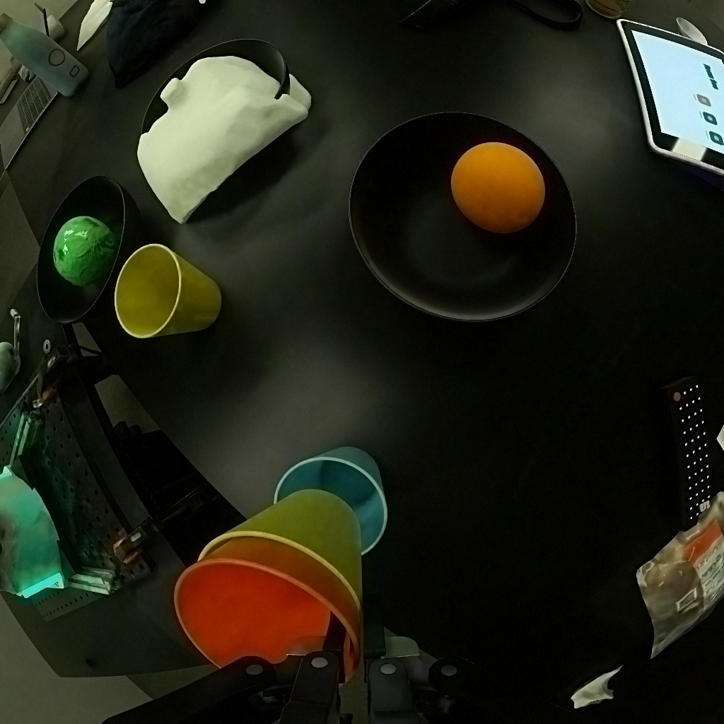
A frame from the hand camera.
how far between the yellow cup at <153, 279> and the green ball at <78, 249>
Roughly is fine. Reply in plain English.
roughly 11 cm
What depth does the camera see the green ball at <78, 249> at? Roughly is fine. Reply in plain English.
I'd say 27 cm.
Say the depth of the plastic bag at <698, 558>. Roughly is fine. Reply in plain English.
It's about 22 cm away.
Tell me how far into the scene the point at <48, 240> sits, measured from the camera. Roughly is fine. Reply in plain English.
Depth: 30 cm.
